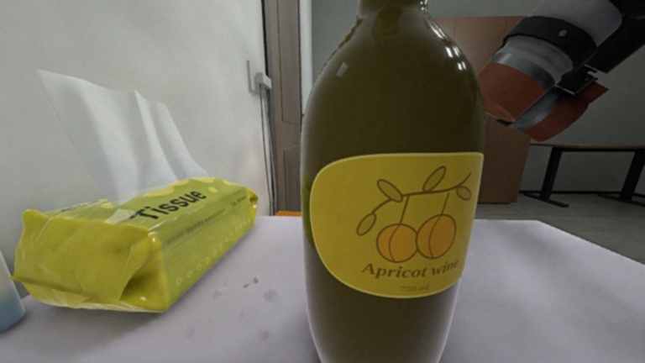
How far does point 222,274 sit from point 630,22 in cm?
60.1

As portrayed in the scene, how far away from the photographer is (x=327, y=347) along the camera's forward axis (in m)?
0.098

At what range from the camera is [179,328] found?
14.1 cm

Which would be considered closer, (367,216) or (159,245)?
(367,216)

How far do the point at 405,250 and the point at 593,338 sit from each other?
18.4 centimetres

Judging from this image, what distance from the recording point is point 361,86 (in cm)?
6.7

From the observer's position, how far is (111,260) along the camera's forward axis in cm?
13.4

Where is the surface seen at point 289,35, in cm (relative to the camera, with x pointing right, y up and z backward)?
(-19.8, 86.9, -120.1)

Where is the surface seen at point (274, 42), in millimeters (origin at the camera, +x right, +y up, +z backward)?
(-216, 623, -902)

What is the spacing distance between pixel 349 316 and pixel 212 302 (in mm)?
135

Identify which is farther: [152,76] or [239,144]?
[239,144]

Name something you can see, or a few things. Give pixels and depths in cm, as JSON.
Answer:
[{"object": "olive green glass bottle", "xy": [390, 79], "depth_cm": 6.4}, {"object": "yellow-green tissue pack", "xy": [154, 239], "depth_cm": 14.1}]

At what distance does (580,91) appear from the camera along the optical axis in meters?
0.350

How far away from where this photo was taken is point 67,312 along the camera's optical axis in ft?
0.508

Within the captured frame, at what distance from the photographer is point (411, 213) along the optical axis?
0.068 m

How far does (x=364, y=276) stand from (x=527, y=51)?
0.278 meters

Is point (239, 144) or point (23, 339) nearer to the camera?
point (23, 339)

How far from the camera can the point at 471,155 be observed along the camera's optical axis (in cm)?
6.9
